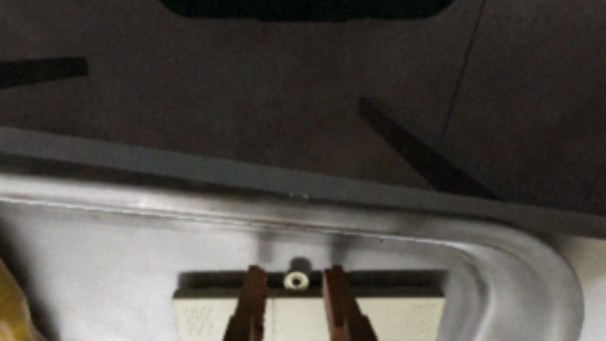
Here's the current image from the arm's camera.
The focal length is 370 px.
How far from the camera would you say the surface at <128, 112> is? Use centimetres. approximately 90.3 cm
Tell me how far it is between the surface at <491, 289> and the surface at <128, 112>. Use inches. approximately 36.2 in
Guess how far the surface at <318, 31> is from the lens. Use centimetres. approximately 87.7 cm
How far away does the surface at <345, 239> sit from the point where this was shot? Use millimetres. approximately 148 mm
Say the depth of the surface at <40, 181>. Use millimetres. approximately 110 mm
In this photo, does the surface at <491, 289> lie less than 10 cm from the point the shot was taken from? no
